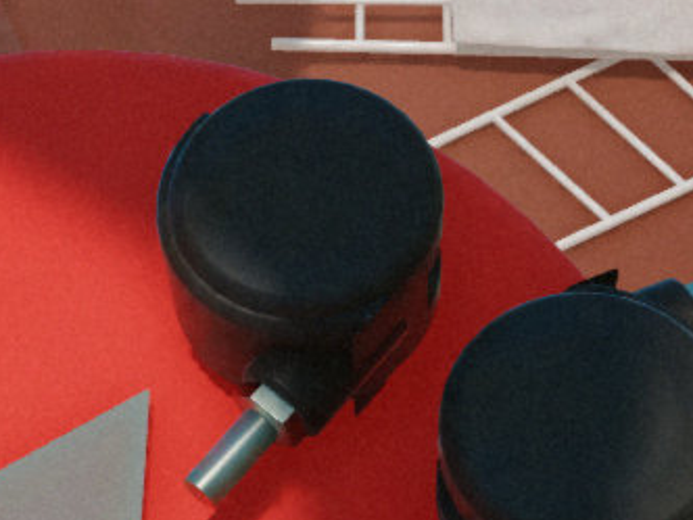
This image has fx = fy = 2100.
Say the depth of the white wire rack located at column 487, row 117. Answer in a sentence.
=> I'd estimate 95.5 centimeters.
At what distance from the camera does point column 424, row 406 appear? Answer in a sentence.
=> I'd say 40.3 centimeters.
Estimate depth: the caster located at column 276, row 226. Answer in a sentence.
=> I'd say 37.2 centimeters.
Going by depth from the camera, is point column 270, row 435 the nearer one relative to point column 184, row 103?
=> Yes.
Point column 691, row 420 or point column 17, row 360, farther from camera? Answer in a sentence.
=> Point column 17, row 360 is the farther one.
